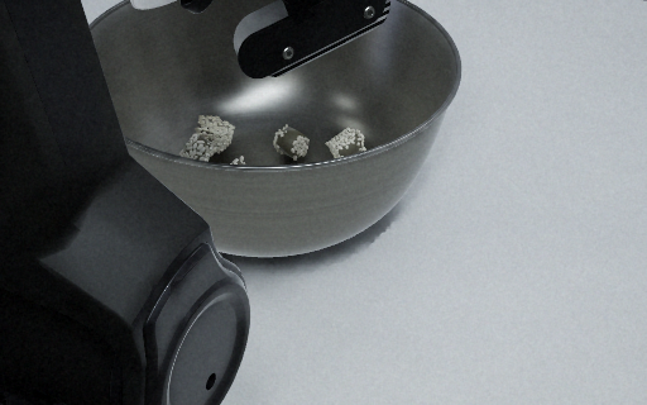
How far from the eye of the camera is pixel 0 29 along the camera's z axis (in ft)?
1.009

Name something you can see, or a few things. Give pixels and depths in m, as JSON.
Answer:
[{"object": "grain-covered block", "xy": [210, 123], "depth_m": 0.783}]

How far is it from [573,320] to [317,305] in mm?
136

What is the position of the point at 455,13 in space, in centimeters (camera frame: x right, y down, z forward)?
(9.9, -14.1, 95.9)

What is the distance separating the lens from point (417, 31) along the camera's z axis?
759 millimetres

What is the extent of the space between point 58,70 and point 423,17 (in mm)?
444

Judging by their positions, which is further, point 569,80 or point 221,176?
point 569,80

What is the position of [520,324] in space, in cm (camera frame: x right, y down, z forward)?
(10.4, 6.4, 67.8)

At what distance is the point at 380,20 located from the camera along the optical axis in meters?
0.606

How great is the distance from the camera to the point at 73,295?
0.362 metres

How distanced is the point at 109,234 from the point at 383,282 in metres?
0.355

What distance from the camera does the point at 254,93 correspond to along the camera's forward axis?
0.815m

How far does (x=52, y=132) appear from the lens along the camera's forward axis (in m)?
0.339

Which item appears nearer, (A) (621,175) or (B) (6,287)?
(B) (6,287)

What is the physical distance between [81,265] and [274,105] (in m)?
0.464

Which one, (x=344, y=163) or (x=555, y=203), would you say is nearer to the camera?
(x=344, y=163)

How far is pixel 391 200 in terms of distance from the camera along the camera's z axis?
689 mm

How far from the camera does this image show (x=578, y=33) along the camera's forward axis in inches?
36.87
